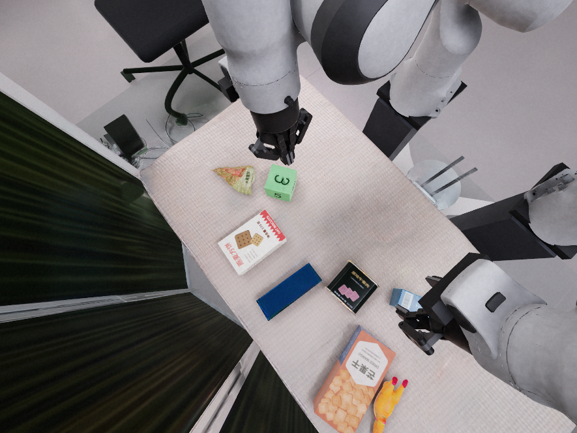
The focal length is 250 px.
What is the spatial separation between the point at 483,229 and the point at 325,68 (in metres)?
0.823

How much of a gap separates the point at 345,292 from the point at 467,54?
0.594m

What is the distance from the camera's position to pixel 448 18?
49.6 cm

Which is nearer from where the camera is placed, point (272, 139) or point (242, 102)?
point (242, 102)

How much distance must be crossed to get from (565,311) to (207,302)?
129.4 centimetres

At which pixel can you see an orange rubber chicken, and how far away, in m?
(382, 405), 0.575 m

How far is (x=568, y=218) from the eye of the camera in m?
0.579

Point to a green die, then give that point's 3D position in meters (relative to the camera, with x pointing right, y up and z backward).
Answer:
(280, 190), at (-0.022, 0.068, -0.652)

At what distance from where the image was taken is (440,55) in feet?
1.817

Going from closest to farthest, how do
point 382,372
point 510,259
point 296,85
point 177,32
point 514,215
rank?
point 296,85, point 382,372, point 514,215, point 510,259, point 177,32

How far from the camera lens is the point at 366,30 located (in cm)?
20.3

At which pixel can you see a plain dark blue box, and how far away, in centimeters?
(300,287), 62.8 centimeters

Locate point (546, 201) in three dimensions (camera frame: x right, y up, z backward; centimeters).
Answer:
(63.8, 3.8, -62.3)

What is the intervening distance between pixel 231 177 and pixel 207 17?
0.987 m

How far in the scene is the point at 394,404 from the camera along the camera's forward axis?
22.76 inches

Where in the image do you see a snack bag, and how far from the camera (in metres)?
(231, 175), 0.699 metres

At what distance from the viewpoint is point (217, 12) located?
236mm

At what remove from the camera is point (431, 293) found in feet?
0.978

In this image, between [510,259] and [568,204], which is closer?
[568,204]

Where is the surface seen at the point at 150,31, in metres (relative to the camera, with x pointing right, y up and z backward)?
(-0.624, 0.835, -1.145)

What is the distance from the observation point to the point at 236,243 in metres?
0.646
